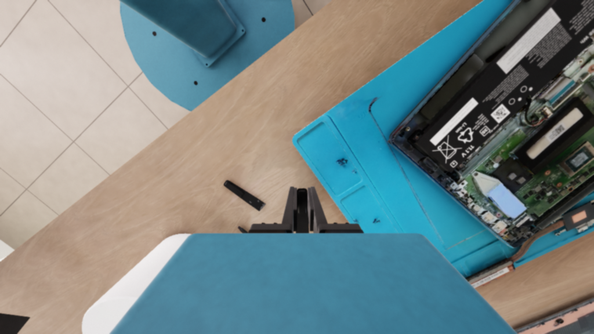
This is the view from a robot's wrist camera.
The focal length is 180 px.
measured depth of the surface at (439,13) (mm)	188
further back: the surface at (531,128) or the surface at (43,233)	surface at (43,233)
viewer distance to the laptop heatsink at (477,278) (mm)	262
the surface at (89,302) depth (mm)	291
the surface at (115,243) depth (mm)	262
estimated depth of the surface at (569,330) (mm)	300
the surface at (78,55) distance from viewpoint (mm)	855
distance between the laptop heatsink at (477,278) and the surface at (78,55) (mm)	1587
